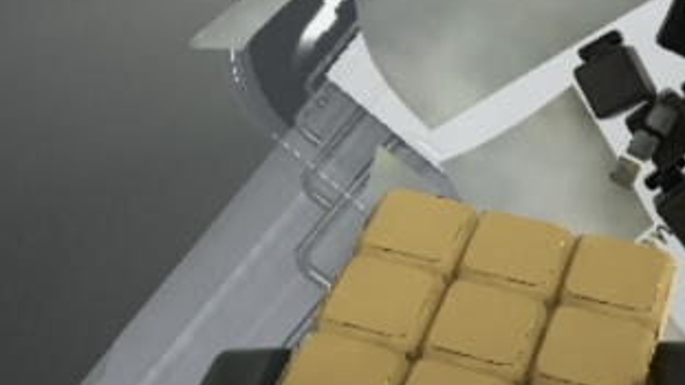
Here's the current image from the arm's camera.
Range to the spot at 545,289?
[1] 2.6 inches
[2] 1.5 inches
[3] 4.7 inches
[4] 8.5 inches
[3]
Given the spot at 569,201 and the spot at 551,302, return the one closer to the camera.
[1] the spot at 551,302
[2] the spot at 569,201
[1]
Taking depth into account, what's the distance between the spot at 531,126 and the spot at 417,331?
[1] 13.3 inches
[2] 22.3 inches
[3] 37.4 inches
[1]
How much distance lies between the spot at 545,289 and the spot at 454,18, point to point?
[1] 13.2 inches
[2] 28.7 inches
[3] 62.5 inches
[4] 136.3 inches
[1]
Does the spot at 417,331 lie farther from the camera than the spot at 454,18?
[1] Yes
[2] No
[2]
40 inches: is the spot at 531,126 farther than that from the camera?
[1] No
[2] Yes
[1]
From the camera, how far is the spot at 523,254?
[1] 2.2 inches
[2] 3.3 inches
[3] 4.9 inches
[4] 7.2 inches
[3]
